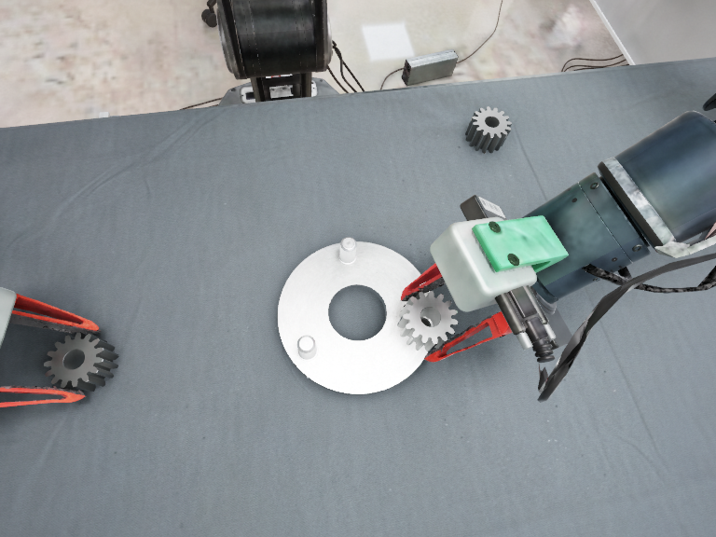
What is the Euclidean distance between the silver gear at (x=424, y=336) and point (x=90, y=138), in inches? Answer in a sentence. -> The distance is about 15.4 inches.
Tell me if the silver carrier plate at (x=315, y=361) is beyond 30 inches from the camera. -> Nope
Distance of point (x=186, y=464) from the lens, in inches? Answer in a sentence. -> It's about 12.2 inches away.
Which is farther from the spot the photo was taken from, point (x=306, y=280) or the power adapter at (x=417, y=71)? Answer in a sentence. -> The power adapter at (x=417, y=71) sits farther back.
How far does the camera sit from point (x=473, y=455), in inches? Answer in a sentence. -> It's 12.8 inches away.
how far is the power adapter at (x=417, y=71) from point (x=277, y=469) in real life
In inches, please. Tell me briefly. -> Around 65.3 inches, point to point.
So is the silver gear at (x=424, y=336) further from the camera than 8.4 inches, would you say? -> Yep
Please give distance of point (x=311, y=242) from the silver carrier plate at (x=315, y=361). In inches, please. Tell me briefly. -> Somewhere around 4.5 inches.
